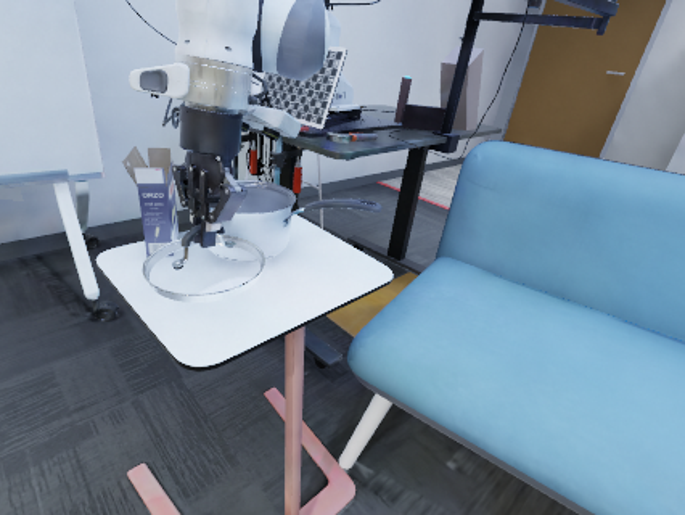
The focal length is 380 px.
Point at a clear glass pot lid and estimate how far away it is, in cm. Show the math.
Pixel: (209, 277)
Edge pixels: (184, 234), (224, 299)
Span in pixels = √((224 − 184)² + (299 − 234)²) = 76 px
Physical span ≈ 10.1 cm
Depth = focal length × physical span ÷ span in pixels = 380 × 10.1 ÷ 76 = 50.5 cm
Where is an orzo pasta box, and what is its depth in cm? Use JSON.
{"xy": [161, 218], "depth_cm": 63.8}
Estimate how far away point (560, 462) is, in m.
0.62
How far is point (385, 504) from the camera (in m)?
0.94
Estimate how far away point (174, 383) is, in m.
1.21
